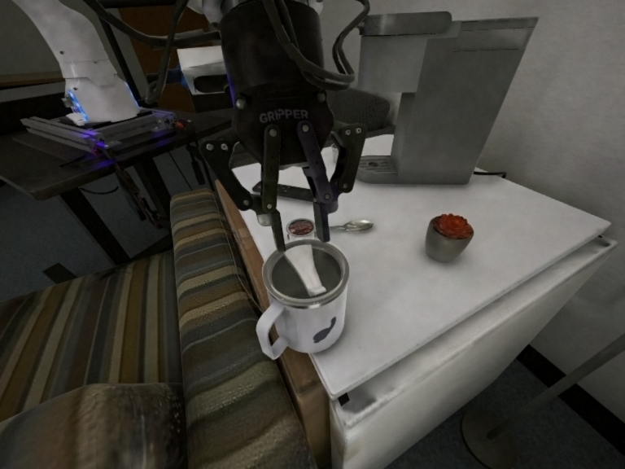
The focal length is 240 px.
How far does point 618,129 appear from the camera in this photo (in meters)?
0.531

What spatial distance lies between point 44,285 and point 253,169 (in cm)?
143.4

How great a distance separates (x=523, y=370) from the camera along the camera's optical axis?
0.882 metres

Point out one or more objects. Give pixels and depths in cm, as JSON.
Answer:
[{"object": "silver spoon", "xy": [348, 226], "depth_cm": 45.7}, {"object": "gray coffeemaker", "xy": [448, 135], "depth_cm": 49.4}, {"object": "succulent", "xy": [447, 234], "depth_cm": 35.7}, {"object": "white mug", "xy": [308, 325], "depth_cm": 24.0}]

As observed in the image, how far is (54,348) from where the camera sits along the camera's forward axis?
0.547 meters

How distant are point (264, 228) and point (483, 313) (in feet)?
1.244

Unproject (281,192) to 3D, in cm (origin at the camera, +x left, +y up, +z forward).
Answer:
(6.8, 9.3, 54.0)

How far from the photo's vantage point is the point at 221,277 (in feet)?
1.449

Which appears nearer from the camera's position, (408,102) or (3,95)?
(408,102)

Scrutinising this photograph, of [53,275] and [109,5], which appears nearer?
[109,5]

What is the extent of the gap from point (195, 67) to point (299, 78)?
12.7 centimetres

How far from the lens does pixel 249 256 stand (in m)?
0.462

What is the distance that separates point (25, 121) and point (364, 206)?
1.062m

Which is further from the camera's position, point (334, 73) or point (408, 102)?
point (408, 102)

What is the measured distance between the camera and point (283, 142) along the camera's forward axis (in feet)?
0.638

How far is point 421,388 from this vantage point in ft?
1.018

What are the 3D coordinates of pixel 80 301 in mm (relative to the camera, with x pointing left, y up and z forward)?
(618, -179, 646)

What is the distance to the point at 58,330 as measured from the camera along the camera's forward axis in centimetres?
58.2
